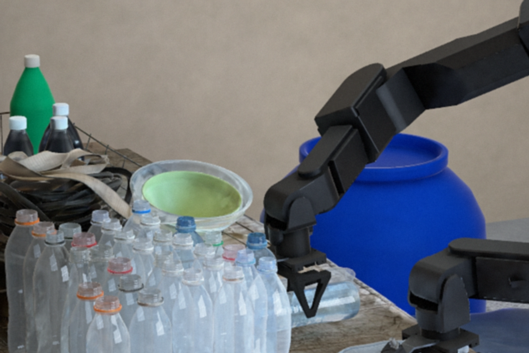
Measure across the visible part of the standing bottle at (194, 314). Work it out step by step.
Physical span ≈ 6.0 cm
Opposite edges: (171, 314), (213, 314)
Span in pixels = 213 - 171 = 42 px
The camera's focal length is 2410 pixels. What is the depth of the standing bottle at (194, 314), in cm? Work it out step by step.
Distance = focal length * physical span / span in pixels = 2410 * 6.0 / 42 = 344.3 cm
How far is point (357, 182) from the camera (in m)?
5.152
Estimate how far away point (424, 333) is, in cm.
345.7
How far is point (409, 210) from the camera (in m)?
5.126
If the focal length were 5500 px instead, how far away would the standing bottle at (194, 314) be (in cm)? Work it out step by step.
Distance = focal length * physical span / span in pixels = 5500 * 6.0 / 42 = 785.7 cm
